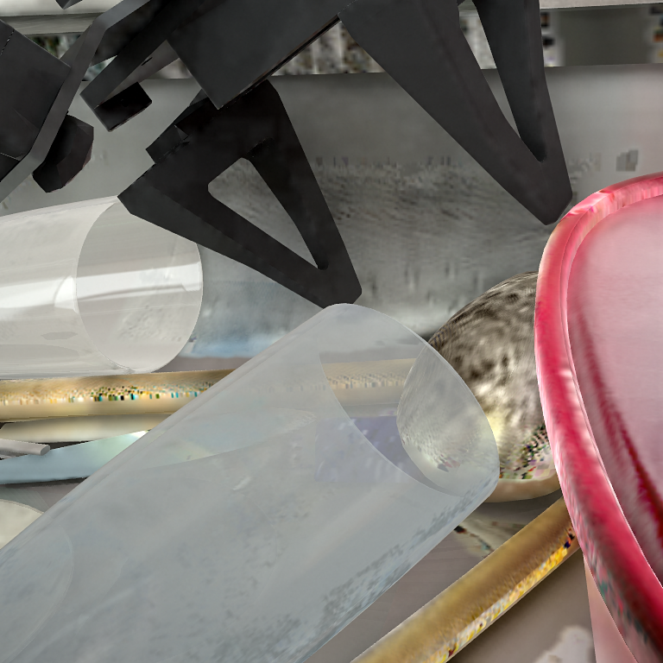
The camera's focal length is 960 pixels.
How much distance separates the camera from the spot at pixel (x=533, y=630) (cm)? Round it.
23

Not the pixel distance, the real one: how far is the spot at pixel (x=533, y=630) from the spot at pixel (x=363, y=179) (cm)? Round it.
19

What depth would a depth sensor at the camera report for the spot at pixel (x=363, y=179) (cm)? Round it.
37

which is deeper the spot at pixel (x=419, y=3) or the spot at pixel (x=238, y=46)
spot at pixel (x=238, y=46)

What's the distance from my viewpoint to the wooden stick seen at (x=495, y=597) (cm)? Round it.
23

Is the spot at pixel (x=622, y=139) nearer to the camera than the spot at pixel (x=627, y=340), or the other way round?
spot at pixel (x=627, y=340)

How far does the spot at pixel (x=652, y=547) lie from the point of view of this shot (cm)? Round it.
12

